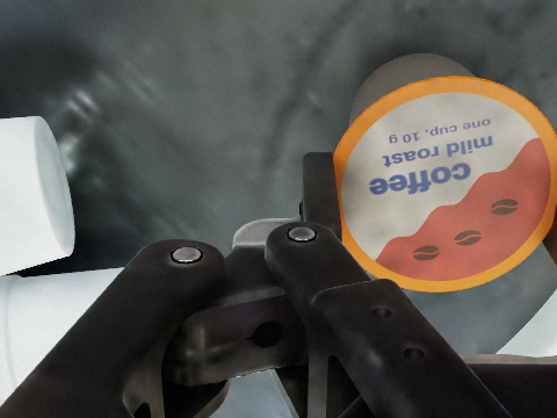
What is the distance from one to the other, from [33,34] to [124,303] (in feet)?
0.38

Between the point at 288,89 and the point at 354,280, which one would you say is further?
the point at 288,89

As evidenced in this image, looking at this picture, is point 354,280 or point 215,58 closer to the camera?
point 354,280

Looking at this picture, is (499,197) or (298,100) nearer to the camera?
(499,197)

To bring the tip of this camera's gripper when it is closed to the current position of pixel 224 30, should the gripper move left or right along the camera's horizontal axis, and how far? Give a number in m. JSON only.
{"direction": "left", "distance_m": 0.050}

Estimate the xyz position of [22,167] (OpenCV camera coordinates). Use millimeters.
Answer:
(-59, -10, 181)

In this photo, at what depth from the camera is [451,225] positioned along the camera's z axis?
16.7 cm

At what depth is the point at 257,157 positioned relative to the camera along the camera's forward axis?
212 millimetres

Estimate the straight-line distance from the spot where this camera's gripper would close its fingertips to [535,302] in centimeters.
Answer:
7.9

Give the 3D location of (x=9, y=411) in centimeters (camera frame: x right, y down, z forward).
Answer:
(-3.1, 2.3, 8.9)

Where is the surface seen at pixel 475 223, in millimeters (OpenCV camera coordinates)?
(43, 3, 167)

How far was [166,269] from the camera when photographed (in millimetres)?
116

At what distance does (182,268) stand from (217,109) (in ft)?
0.32

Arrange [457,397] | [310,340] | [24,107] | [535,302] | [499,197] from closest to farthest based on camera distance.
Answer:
[457,397] < [310,340] < [499,197] < [24,107] < [535,302]

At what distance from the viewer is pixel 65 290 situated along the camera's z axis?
0.670 feet

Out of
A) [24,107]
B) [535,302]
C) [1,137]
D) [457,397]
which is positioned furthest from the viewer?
[535,302]

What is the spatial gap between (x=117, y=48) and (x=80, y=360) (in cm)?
12.0

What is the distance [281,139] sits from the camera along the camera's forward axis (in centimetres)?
21.0

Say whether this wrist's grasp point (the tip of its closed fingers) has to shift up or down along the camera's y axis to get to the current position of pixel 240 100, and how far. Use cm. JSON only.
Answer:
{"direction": "up", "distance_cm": 2.4}

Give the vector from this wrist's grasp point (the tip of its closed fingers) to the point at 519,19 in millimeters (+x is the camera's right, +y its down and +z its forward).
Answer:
(25, -43, 20)

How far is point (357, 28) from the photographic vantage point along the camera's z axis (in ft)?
0.64

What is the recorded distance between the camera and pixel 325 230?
0.13 meters

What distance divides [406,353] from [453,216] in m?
0.08

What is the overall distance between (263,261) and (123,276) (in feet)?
0.08

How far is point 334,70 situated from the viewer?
0.20m

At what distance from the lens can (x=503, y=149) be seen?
159mm

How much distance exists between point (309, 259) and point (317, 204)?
25 mm
